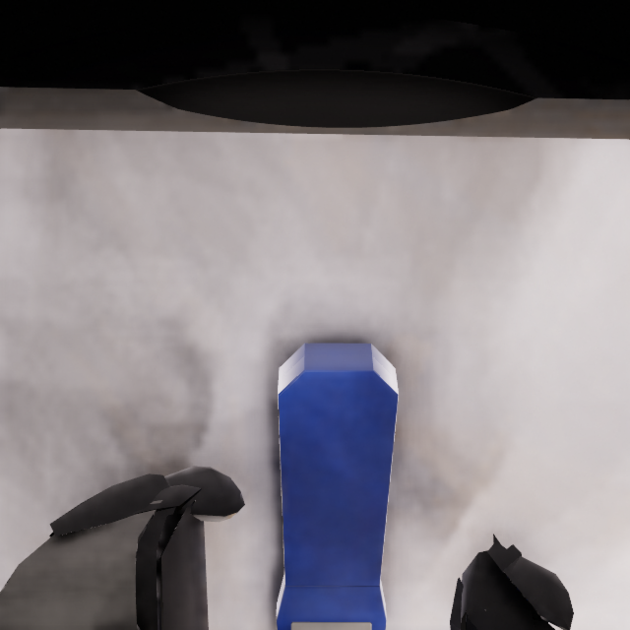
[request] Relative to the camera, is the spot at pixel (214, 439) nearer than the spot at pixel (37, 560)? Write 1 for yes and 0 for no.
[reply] 0
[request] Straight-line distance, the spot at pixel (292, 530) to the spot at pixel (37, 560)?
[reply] 4.9 cm
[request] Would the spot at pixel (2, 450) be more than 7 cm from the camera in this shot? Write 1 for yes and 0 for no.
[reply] 1
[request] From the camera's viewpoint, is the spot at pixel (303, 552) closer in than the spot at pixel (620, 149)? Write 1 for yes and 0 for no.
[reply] 0
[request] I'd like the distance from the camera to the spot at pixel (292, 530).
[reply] 12.8 cm
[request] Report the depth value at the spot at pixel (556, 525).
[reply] 13.8 cm
